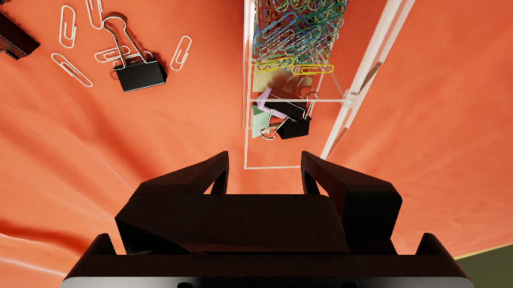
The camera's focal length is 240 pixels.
### How far away is the black binder clip @ (155, 75) from the hand's fingertips? A rough figure will do.
10 centimetres

### How far away is pixel (499, 7) from the hand's fingertips? A rough figure will do.
21 centimetres

### How far away is pixel (217, 24) from the hand's fingertips? A rough figure will do.
10 centimetres

### How far away is pixel (179, 53) from the hand's fingertips? A rough figure will do.
10 centimetres

